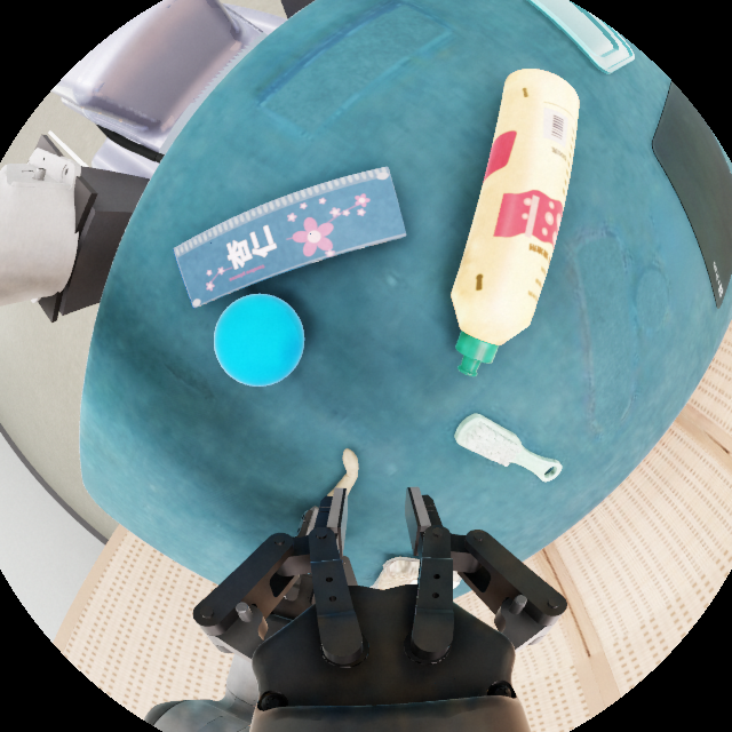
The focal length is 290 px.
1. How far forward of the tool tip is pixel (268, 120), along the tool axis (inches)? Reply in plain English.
Still 1.9 in.
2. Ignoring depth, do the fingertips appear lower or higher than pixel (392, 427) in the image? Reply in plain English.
In the image, the fingertips appear lower than pixel (392, 427).
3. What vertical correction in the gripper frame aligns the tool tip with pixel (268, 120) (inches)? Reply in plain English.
The gripper should go 10.2 in up.
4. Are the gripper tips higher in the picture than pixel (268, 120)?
No.
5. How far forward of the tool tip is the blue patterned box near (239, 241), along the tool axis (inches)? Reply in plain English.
Still 1.7 in.
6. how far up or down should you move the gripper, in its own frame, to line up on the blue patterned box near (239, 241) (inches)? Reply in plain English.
It's 6.2 in up in the gripper's frame.
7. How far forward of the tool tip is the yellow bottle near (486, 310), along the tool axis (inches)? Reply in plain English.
Still 1.0 in.
